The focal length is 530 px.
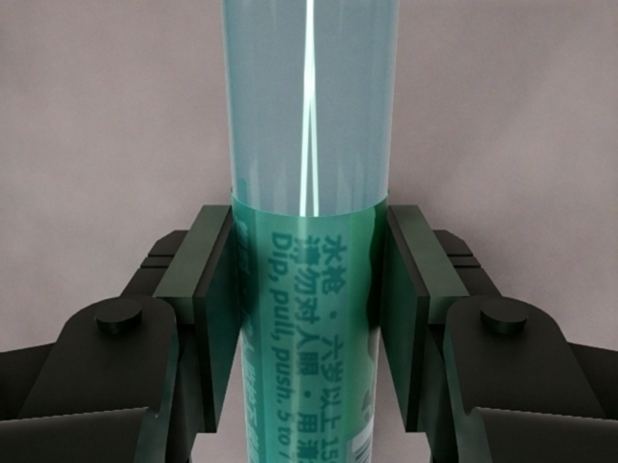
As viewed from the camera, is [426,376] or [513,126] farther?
[513,126]

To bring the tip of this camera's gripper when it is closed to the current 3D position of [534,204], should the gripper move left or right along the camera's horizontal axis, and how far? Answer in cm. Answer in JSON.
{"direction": "right", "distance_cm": 4.6}

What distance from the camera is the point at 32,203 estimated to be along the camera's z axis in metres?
0.142

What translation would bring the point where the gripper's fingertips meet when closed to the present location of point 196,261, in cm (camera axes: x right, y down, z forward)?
(-1.6, -0.2, -2.3)

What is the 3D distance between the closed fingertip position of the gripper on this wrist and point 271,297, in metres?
0.013

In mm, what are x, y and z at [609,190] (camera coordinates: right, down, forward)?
(60, -8, 106)

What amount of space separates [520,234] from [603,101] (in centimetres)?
3.0

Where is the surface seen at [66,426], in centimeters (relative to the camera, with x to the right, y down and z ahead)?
(-1.7, 1.4, 3.8)

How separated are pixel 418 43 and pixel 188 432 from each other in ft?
0.266

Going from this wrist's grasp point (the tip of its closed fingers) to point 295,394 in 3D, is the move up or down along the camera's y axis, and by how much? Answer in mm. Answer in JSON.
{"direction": "down", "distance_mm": 23}

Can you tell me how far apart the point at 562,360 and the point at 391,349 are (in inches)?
1.43

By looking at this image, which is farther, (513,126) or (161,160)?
(161,160)

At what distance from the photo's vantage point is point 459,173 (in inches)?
4.40

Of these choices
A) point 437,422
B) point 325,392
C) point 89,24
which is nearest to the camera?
point 437,422

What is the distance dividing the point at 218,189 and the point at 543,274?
0.248 feet

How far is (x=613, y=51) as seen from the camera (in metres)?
0.097

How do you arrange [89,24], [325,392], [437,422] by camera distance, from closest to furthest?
[437,422]
[325,392]
[89,24]

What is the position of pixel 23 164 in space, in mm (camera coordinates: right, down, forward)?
(-74, -17, 138)

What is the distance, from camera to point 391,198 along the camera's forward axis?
0.386 feet

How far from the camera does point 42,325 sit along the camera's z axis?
0.159 meters

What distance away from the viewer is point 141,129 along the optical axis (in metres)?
0.126

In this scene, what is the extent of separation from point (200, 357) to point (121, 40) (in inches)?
3.20

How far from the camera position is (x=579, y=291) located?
11.5 centimetres

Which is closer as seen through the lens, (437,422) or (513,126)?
(437,422)

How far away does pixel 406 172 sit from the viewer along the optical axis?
0.115 metres

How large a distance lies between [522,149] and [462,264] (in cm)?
3.7

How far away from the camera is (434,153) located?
0.112 m
